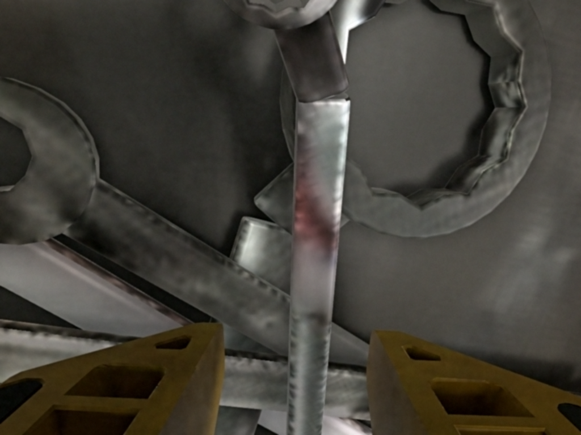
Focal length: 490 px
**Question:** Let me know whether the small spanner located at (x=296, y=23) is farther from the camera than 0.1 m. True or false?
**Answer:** False.

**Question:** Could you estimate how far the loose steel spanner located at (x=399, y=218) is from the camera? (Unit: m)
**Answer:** 0.113 m.

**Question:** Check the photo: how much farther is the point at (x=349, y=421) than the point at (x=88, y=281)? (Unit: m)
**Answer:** 0.034 m.

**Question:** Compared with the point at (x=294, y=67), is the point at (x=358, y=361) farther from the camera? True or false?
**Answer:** True.

